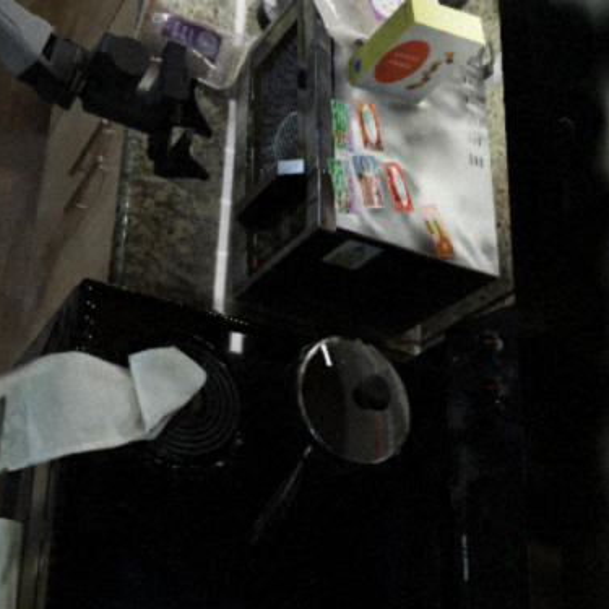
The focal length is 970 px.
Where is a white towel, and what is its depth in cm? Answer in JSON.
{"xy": [130, 403], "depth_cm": 137.5}
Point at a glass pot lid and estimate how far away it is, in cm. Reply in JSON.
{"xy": [359, 411], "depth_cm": 144.3}
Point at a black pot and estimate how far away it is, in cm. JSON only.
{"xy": [285, 401], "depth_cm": 144.9}
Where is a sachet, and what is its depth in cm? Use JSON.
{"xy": [375, 143], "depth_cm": 147.2}
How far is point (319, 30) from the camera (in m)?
1.499
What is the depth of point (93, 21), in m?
2.266
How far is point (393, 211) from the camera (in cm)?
144.6
